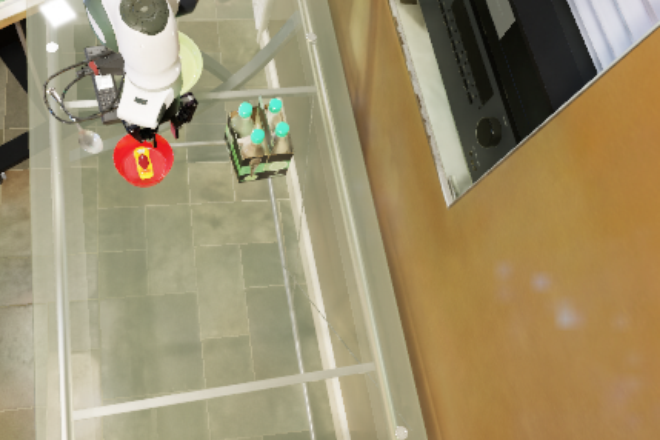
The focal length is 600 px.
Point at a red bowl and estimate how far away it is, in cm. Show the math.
Location: (166, 159)
Opposite edges: (114, 160), (173, 160)
Size in the image = 173 − 114 = 59 px
Actual size ≈ 11.9 cm
Depth = focal length × actual size ÷ size in the image = 600 × 11.9 ÷ 59 = 121.0 cm
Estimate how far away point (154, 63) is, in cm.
87.6
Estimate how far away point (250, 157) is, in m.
1.172
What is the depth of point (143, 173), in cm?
122.5
